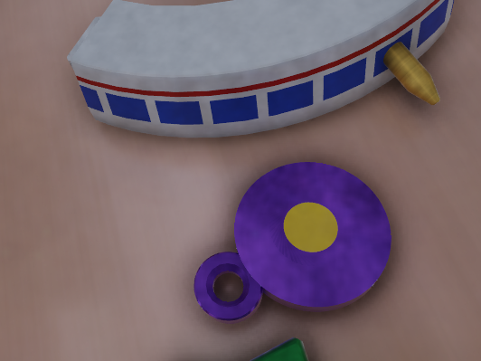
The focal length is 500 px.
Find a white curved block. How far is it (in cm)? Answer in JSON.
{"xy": [287, 39], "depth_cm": 13.0}
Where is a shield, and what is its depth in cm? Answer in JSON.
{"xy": [318, 218], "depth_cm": 12.4}
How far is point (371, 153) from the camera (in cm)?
14.0
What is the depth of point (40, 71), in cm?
18.0
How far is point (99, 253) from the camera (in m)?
0.142
